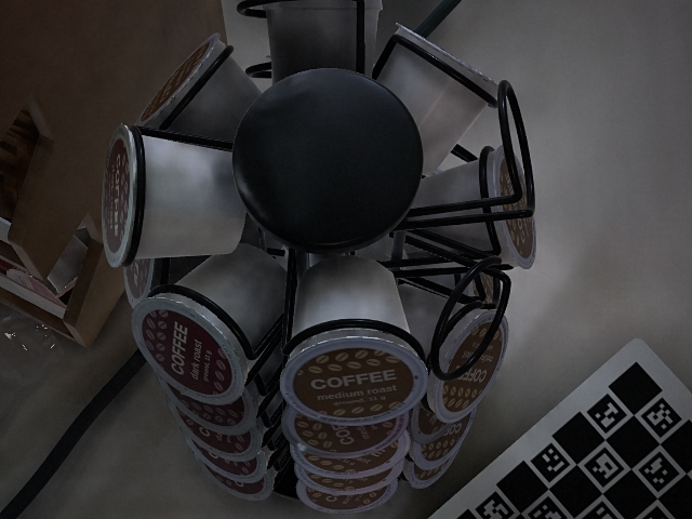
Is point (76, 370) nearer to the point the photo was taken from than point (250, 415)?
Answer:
no
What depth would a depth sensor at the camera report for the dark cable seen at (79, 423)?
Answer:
755 millimetres
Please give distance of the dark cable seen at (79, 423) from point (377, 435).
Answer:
274 millimetres
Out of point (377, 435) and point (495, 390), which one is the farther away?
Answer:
point (495, 390)
